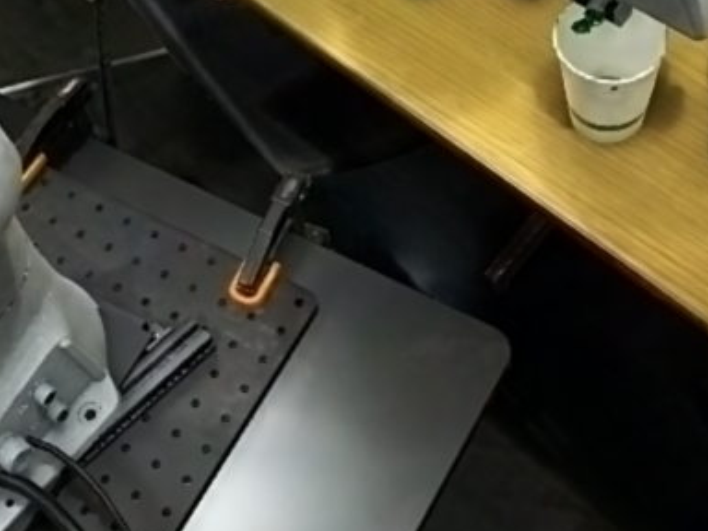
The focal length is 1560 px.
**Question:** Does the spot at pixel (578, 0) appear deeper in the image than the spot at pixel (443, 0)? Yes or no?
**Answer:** No.

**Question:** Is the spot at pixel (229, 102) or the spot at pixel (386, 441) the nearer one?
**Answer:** The nearer one is the spot at pixel (386, 441).

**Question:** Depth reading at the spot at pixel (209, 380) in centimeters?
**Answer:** 113.6 cm, roughly.

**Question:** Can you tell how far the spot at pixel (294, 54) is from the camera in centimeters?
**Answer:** 166.9 cm or so.

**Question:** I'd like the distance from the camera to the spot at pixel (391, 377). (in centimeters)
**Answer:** Depth: 113.7 cm.

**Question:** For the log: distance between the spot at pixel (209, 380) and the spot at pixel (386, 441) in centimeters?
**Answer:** It comes to 13.5 cm.

